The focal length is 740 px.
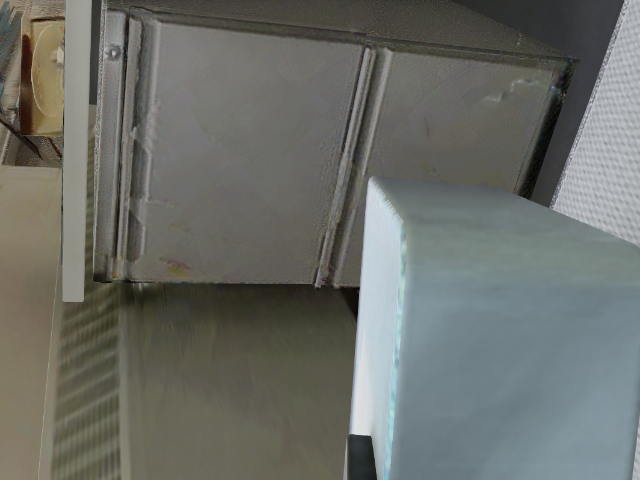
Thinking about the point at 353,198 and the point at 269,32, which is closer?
the point at 269,32

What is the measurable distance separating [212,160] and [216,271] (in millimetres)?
175

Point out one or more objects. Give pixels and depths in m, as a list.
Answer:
- filing cabinet drawer [270,131]: 0.997 m

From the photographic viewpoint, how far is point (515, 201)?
185 millimetres

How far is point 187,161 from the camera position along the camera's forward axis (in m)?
0.99

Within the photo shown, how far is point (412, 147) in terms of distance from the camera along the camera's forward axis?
3.504 feet

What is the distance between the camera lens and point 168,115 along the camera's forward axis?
0.95m

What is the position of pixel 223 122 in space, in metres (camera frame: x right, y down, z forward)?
(-0.128, -0.156, 0.974)

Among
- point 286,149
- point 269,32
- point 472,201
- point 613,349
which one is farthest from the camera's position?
point 286,149

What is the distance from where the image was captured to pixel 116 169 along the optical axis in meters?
0.97

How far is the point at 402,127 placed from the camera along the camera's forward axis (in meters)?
1.05

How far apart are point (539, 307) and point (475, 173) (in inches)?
40.41

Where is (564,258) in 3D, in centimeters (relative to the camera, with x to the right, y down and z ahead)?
(4.0, 0.3, 12.1)

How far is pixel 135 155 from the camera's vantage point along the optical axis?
3.206 ft

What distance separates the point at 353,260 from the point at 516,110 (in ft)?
1.07

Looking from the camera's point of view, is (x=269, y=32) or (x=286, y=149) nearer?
(x=269, y=32)

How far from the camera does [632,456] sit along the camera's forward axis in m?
0.12
